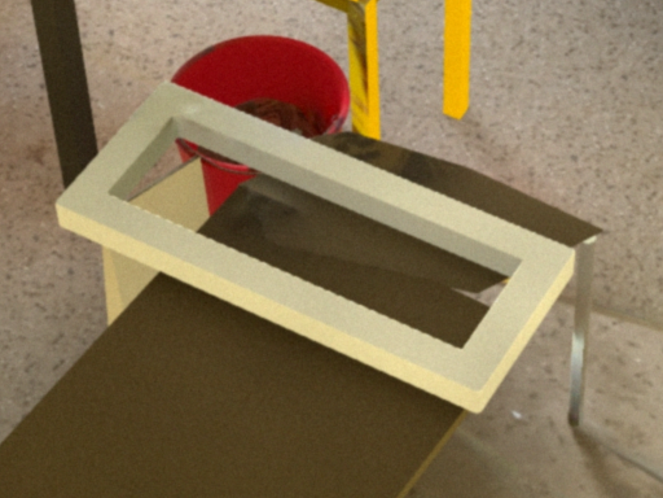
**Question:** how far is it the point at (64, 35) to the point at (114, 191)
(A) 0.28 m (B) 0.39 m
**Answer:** B

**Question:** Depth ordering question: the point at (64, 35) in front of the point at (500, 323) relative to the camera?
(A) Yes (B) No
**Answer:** B

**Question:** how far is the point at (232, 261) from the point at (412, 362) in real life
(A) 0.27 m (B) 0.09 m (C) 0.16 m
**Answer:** A

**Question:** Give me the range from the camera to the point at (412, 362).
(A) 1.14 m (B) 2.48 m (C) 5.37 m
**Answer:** B

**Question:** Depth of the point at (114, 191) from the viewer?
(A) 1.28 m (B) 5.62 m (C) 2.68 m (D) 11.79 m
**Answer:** C

